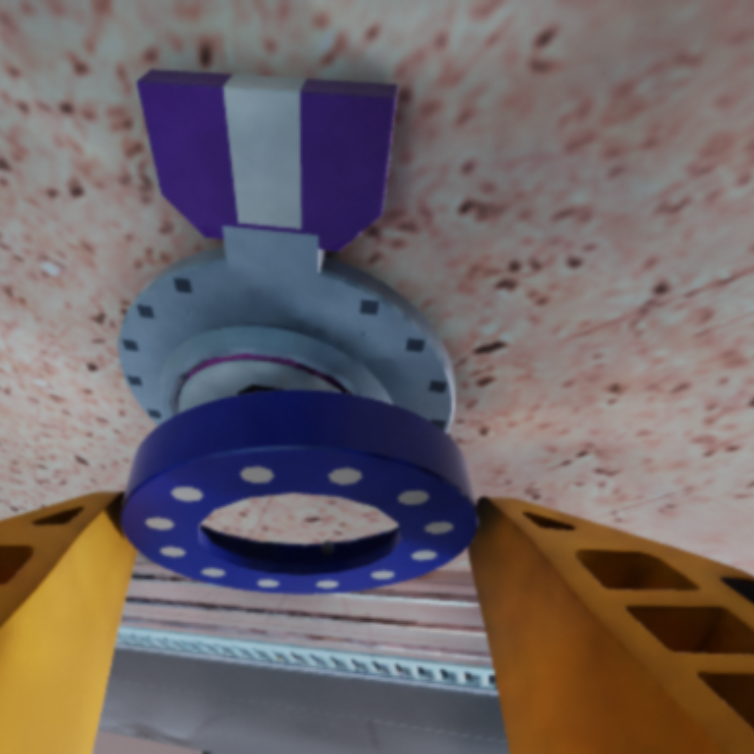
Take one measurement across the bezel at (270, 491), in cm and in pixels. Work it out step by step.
Real span ≈ 5.2 cm
Opposite edges: (126, 491), (472, 491)
Span in the image = 472 - 126 = 346 px
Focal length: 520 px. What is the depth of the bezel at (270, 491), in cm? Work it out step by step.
Depth = focal length · real span / span in the image = 520 · 5.2 / 346 = 7.8 cm
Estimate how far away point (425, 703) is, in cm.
29.5
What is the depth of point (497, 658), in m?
0.085
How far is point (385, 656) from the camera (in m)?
0.250
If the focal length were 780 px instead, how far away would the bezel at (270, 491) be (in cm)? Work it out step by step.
Depth = focal length · real span / span in the image = 780 · 5.2 / 346 = 11.7 cm
